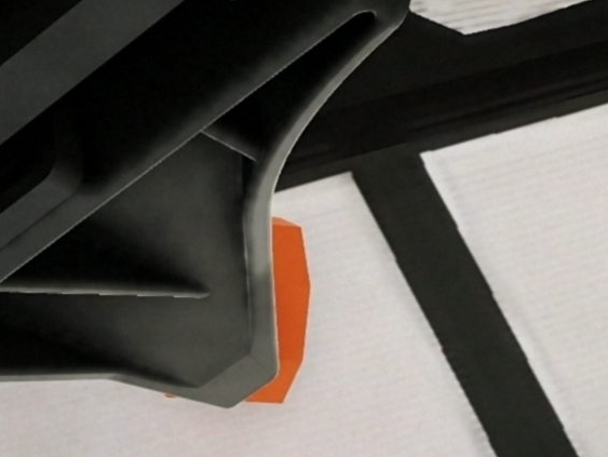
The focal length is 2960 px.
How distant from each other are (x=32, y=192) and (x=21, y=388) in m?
0.129

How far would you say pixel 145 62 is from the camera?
0.397 meters

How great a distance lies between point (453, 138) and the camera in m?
0.558

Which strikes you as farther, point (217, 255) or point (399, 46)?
point (399, 46)

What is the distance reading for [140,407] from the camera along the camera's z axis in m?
0.517

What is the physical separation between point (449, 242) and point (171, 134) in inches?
6.39

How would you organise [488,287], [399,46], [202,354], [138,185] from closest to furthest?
[138,185]
[202,354]
[488,287]
[399,46]

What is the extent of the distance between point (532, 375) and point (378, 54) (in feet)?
0.258

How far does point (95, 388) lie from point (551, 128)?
0.105 meters

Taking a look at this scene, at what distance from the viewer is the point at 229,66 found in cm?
38.3

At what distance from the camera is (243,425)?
516 mm

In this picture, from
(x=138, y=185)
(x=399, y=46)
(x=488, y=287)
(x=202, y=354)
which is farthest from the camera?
(x=399, y=46)

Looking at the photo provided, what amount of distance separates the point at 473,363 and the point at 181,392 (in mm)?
75

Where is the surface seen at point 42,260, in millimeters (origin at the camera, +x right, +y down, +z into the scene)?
(-37, 5, 421)

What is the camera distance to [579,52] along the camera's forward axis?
574 millimetres

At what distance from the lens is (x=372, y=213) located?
21.51 inches

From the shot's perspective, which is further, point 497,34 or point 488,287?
point 497,34

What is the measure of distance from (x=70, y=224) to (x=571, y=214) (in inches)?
6.70

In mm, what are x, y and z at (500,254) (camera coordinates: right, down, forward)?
(36, 5, 542)

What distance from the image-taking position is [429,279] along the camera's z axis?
1.765 ft

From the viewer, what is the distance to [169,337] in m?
0.458

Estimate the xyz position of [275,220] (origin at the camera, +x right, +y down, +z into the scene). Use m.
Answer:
(-0.005, -0.001, 0.487)
